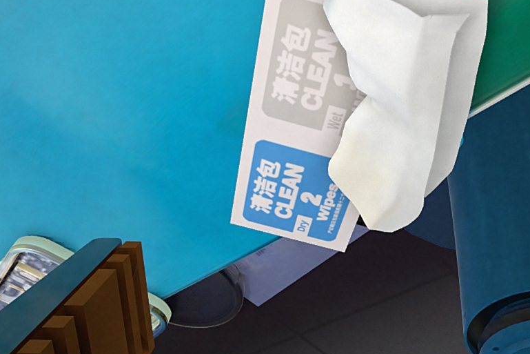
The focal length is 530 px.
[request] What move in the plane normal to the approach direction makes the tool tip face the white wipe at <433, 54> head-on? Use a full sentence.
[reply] To aim the arm at the white wipe at <433, 54>, jog it 1.4 cm right and 2.7 cm up.
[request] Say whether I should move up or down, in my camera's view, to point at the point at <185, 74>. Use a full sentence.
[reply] Pointing the TCP at the point at <185, 74> means moving it in the image up.
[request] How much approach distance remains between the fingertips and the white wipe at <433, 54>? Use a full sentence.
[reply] The approach-axis offset between the TCP and the white wipe at <433, 54> is 7.5 cm.
